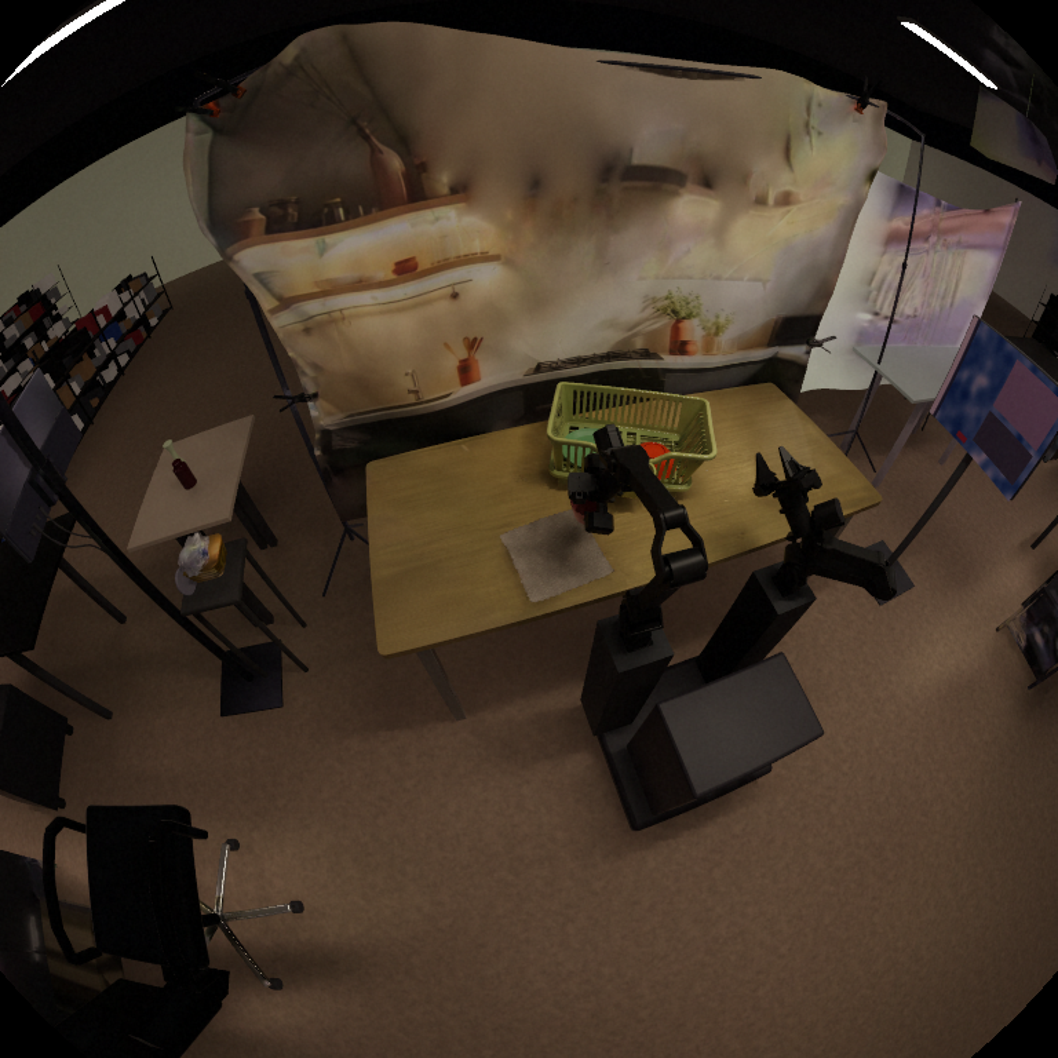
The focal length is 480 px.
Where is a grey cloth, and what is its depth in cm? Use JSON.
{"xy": [558, 554], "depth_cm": 121.0}
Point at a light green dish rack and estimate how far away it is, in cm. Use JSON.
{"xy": [690, 424], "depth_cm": 134.2}
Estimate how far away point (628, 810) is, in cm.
131.1
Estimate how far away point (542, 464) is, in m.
1.420
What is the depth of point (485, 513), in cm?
130.6
